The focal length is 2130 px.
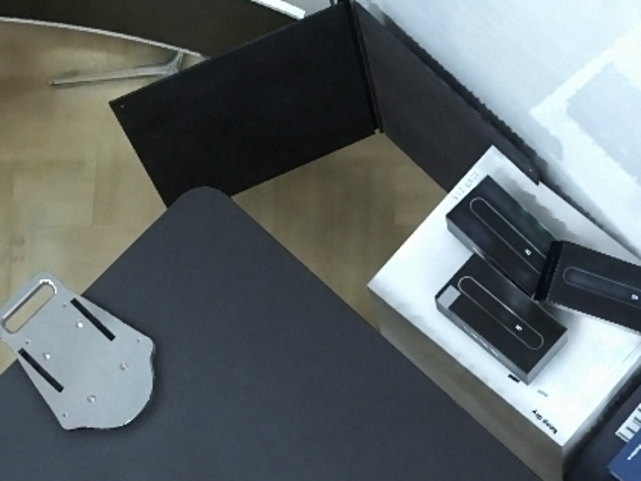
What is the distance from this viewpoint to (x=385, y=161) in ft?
13.800

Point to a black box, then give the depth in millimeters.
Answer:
[487, 203], 3499 millimeters

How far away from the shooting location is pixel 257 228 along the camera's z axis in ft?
11.133

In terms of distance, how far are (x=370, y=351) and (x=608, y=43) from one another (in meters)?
0.704

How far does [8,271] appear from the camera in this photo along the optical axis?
4.222m

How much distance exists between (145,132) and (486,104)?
24.46 inches

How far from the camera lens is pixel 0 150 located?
169.45 inches

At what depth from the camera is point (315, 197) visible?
419.9 cm

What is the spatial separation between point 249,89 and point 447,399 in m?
0.802

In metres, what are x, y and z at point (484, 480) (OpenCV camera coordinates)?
(0.249, 0.364, 3.226)

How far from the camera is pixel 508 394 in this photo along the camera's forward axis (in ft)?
11.395

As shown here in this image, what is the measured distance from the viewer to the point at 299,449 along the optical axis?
10.739 ft

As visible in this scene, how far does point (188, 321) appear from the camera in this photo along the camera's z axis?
11.016 feet

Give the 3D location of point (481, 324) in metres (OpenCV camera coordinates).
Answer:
(0.260, 0.136, 3.437)

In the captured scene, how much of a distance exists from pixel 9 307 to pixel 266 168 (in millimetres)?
907

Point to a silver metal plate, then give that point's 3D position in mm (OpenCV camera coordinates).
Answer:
(109, 370), at (-328, 201, 3327)
